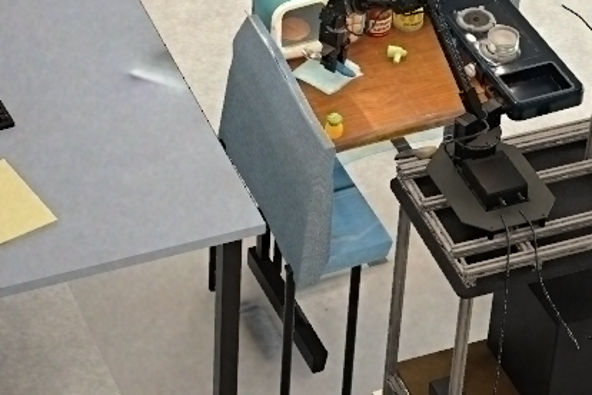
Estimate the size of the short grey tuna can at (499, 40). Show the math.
Real size ≈ 6.9 cm
Edge pixels: (487, 40), (519, 40)
Size in pixels = 519 − 487 = 32 px
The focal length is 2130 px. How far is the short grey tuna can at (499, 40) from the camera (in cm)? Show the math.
Distance = focal length × real size ÷ size in pixels = 2130 × 6.9 ÷ 32 = 459.3 cm
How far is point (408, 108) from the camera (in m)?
4.446
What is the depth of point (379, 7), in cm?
427.2
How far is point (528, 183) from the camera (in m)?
4.190
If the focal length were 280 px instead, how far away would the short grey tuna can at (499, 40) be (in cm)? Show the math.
Distance = focal length × real size ÷ size in pixels = 280 × 6.9 ÷ 32 = 60.4 cm
